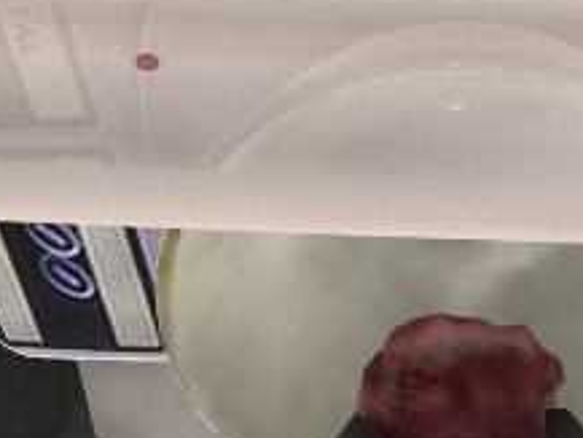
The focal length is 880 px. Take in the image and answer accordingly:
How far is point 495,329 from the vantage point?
0.130 meters

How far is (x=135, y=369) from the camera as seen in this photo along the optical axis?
1.006 feet

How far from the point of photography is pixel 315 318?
0.195m

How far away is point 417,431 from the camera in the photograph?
5.00 inches

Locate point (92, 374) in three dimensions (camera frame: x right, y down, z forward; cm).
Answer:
(-6.4, 5.1, 31.1)

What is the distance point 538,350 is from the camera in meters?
0.130

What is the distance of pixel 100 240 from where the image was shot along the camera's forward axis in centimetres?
24.8

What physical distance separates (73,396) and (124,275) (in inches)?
11.44

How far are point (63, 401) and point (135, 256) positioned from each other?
0.297 meters

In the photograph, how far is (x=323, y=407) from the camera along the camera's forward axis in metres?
0.188

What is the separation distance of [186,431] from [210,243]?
170 millimetres

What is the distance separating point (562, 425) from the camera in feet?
0.415

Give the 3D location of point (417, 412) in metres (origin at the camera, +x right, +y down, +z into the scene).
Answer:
(0.018, 0.028, 0.127)

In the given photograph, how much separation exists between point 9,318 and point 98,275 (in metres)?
0.038
